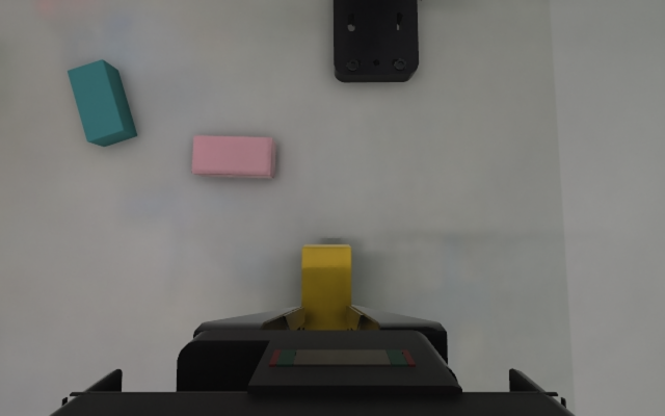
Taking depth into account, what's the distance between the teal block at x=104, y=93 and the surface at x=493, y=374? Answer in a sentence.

My estimate is 38.7 cm.

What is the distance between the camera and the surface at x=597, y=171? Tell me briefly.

17.0 cm or so.

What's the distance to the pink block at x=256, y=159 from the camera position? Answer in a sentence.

It's roughly 15.9 cm from the lens.

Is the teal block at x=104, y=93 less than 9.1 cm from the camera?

No

